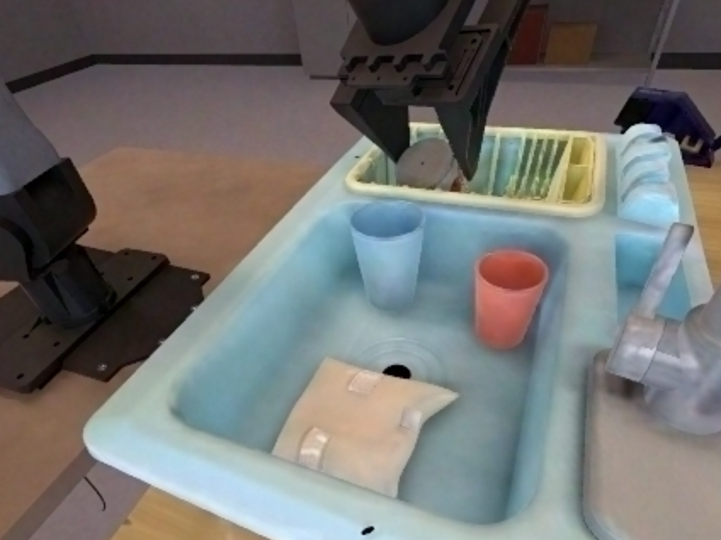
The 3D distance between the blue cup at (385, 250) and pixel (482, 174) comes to 20cm.
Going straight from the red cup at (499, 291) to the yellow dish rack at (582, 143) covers 20cm.
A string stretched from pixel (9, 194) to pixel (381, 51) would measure 28cm.
